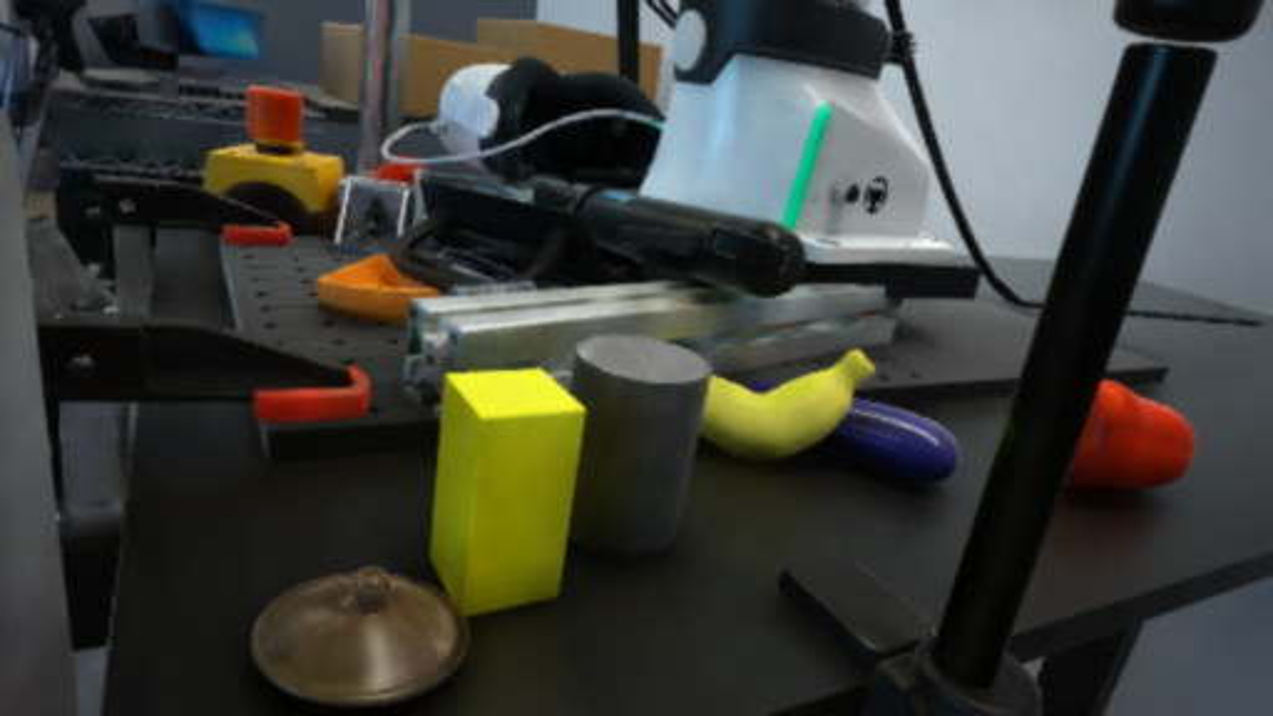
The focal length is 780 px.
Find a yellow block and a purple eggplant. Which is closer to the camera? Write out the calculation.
Yellow block: at (481, 473), depth ~ 19.7 cm
Purple eggplant: at (888, 433), depth ~ 33.2 cm
Comparison: 19.7 < 33.2
Closer to the camera: yellow block
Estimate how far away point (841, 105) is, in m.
0.445
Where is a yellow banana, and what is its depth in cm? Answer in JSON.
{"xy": [742, 408], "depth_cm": 32.6}
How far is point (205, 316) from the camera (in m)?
0.397
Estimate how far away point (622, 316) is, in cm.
33.2
